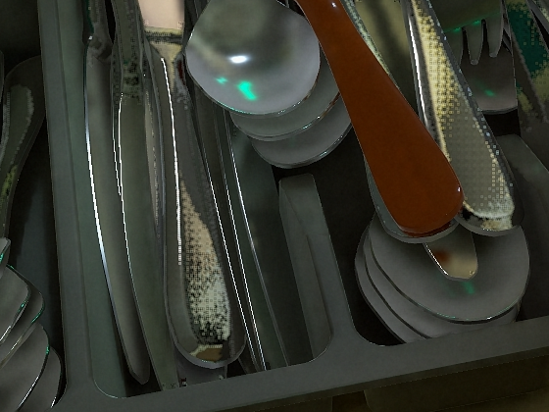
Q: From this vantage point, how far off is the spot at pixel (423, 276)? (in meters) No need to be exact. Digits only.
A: 0.34
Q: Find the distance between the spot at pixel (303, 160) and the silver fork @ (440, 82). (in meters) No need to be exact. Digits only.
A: 0.05
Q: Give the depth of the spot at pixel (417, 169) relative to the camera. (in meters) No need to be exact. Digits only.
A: 0.34
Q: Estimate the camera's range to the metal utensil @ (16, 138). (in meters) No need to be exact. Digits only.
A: 0.40
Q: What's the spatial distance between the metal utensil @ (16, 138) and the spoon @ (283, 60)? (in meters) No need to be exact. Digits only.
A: 0.09
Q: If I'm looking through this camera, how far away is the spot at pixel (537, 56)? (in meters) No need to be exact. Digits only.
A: 0.39
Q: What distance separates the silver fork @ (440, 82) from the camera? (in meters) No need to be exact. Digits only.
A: 0.37
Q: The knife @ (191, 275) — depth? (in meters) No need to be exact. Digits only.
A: 0.36
